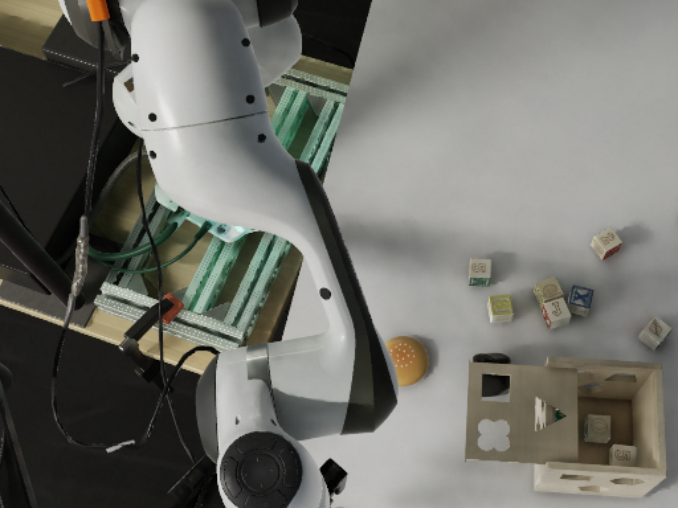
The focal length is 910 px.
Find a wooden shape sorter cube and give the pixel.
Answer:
(581, 470)

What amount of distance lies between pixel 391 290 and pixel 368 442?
0.736 ft

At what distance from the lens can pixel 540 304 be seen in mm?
1282

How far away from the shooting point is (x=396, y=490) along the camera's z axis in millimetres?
1194

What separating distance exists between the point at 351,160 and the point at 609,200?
0.40 metres

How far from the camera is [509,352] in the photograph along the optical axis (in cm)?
126.1

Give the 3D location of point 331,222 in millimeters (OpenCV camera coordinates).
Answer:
(-6, -27, 807)

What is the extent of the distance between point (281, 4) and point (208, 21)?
11.3 cm

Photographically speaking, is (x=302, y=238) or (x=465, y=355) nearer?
(x=302, y=238)

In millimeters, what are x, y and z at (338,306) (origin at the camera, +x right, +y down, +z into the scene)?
(0, 47, 818)

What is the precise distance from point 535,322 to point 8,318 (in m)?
1.71

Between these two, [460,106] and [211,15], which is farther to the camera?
[460,106]

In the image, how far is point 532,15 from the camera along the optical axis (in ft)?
4.93

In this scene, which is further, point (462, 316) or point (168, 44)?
point (462, 316)

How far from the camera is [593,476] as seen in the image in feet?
3.50

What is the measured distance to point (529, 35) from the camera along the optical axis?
4.877 feet

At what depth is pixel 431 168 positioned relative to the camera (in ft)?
4.58

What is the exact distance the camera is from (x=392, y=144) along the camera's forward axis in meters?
1.42
